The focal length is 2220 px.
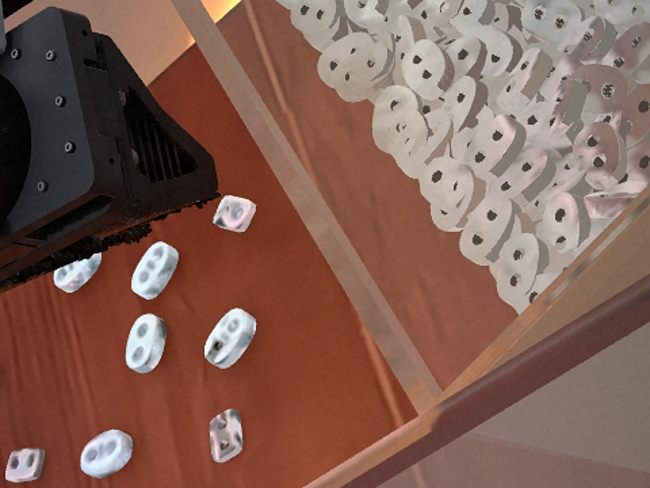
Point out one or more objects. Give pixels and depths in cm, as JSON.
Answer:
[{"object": "loose white component", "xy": [234, 216], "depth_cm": 83.2}, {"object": "small white oval component", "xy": [99, 452], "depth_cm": 82.2}]

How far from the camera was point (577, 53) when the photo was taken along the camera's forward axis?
0.699 meters

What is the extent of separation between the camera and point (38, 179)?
0.705 m

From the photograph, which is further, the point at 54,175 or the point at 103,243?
the point at 103,243

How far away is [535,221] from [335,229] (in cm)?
7.6

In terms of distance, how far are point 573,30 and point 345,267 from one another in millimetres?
140

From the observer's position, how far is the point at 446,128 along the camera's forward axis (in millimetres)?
700

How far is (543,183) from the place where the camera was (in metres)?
0.673

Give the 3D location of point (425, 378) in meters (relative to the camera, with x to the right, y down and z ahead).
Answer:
(0.026, 0.035, 0.577)

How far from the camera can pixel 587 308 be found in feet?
1.850

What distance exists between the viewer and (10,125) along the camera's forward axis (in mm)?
703

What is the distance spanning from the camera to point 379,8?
0.737 m

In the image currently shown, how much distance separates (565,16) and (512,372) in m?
0.227

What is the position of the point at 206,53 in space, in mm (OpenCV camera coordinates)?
(-37, -60, 700)

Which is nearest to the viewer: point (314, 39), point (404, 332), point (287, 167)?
point (404, 332)

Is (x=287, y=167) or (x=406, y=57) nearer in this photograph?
(x=287, y=167)

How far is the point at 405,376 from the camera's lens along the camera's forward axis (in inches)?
22.82

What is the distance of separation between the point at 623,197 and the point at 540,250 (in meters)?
0.029
